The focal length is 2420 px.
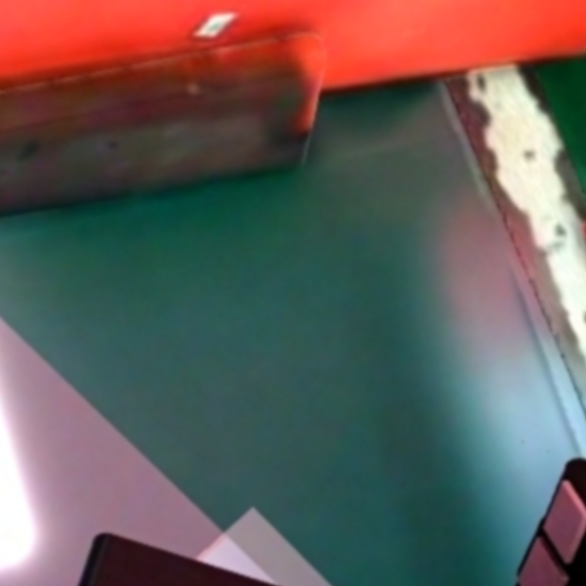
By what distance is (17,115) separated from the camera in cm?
100.7

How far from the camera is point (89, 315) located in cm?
104.8

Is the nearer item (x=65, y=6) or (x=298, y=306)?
(x=65, y=6)

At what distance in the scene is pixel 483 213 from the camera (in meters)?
1.10

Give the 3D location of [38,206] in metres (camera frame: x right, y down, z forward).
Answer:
(-0.111, -0.038, 1.060)

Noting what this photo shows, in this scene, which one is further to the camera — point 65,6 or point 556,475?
point 556,475

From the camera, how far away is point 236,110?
1039mm

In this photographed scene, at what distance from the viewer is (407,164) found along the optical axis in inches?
43.38

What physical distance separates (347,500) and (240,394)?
6.5cm

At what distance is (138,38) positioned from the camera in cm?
101.1

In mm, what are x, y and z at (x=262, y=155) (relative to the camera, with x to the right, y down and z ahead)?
(-13, -61, 1074)

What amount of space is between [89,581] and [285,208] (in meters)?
0.39

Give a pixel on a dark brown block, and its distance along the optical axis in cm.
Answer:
(159, 102), 101.9 cm

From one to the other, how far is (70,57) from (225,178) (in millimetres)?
105

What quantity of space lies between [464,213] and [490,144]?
0.04m

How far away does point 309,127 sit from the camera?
1.07 metres

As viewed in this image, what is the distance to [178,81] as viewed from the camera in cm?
101.9
